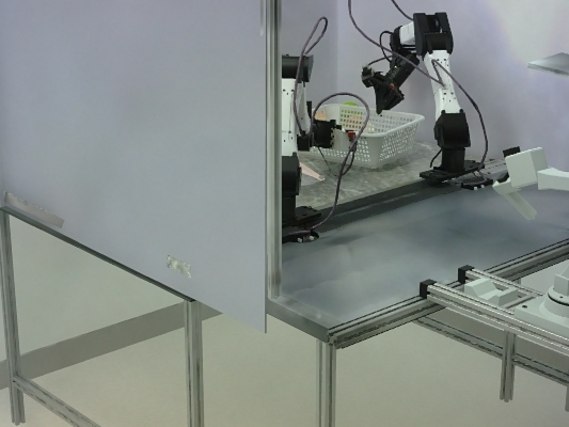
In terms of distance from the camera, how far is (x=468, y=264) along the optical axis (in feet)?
8.570

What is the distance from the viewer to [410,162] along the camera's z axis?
11.049 feet

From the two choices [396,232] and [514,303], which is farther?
[396,232]

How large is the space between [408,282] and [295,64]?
0.643m

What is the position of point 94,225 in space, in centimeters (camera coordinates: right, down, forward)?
(-46.3, 3.0, 289.0)

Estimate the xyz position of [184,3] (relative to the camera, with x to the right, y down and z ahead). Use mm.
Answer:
(-206, -430, 2432)

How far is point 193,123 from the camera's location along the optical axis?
2492 mm

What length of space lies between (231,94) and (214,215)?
27.7 cm

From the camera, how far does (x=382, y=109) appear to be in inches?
136.63

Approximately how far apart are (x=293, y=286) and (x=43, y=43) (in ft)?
3.054

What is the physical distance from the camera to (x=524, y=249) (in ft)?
8.861

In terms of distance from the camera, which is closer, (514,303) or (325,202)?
(514,303)

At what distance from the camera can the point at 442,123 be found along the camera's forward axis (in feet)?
10.375

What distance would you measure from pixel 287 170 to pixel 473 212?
1.643ft

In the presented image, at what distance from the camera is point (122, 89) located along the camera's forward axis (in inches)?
105.28

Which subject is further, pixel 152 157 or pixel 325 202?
pixel 325 202

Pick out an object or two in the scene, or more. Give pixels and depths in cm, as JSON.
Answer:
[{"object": "white plastic basket", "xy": [372, 148], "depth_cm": 324.3}]

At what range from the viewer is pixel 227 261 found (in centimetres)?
249.8
